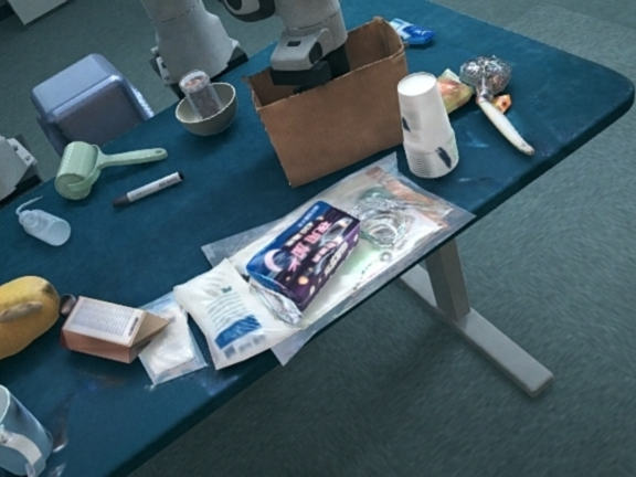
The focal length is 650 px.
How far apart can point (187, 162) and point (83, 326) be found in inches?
15.93

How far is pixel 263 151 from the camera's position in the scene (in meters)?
1.14

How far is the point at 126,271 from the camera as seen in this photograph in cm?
103.0

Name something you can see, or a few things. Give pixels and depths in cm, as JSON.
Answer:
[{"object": "yellow plush toy", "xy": [0, 317], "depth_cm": 91.0}]

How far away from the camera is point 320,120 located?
3.200ft

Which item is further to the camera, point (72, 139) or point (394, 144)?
point (72, 139)

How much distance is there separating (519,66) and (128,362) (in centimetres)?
78.0

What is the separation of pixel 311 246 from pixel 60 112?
2.822 ft

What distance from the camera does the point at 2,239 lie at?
120.0 cm

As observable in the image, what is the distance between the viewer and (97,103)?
147.0cm

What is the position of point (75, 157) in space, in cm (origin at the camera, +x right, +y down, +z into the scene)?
(-45.6, -15.3, 120.3)

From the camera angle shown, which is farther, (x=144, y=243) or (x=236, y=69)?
(x=236, y=69)

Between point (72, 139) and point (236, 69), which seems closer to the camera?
point (236, 69)

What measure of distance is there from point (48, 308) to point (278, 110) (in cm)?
44.7

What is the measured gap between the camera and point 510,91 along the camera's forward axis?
1.05 meters

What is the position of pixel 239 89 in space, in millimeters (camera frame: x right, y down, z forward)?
(-161, -303, 1313)

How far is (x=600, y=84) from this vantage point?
1.00m

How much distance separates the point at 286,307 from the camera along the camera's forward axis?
33.10 inches
